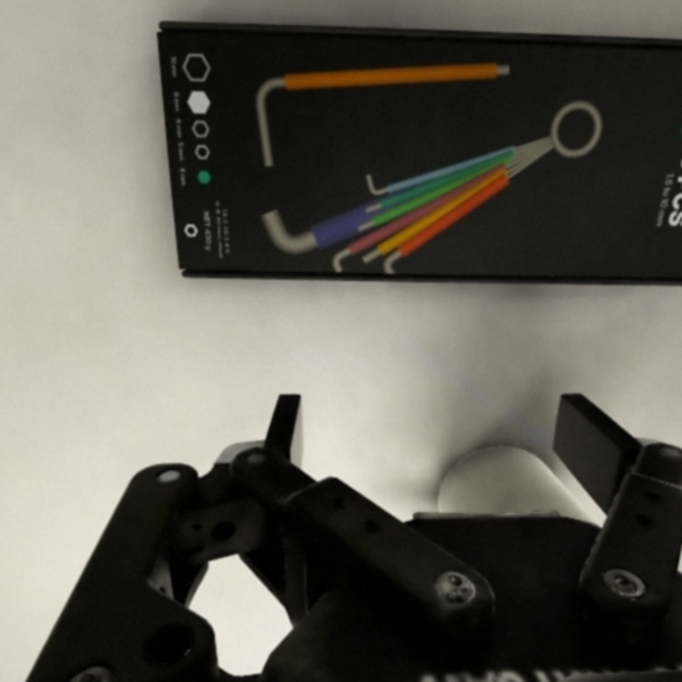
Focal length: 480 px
depth of the spot at x=168, y=265 relative to the black hex key set box @ x=400, y=151, how much more
In millimetres, please. Use a full sentence.

The spot at x=168, y=265 is farther from the camera than the black hex key set box @ x=400, y=151 by 48 millimeters.

When you look at this photo, can you tell me which of the two, the spot at x=354, y=260 or the spot at x=375, y=364, is positioned farther away from the camera that took it? Use a full sentence.

Given the spot at x=354, y=260 and the spot at x=375, y=364, the farther one from the lens is the spot at x=375, y=364.

I wonder if the spot at x=399, y=211 is further away from the camera than the spot at x=508, y=645.

yep

Does the spot at x=344, y=558 or the spot at x=591, y=161 sit farther from the camera? Use a full sentence.

In terms of distance to the camera, between the spot at x=344, y=558 and the spot at x=591, y=161 the larger belongs to the spot at x=591, y=161.

Compute the norm of the vector from the black hex key set box @ x=400, y=151 to the spot at x=168, y=265. In millimetres, please. Use a full sentence.

The estimated distance from the spot at x=168, y=265 to the black hex key set box @ x=400, y=151 is 127 millimeters.

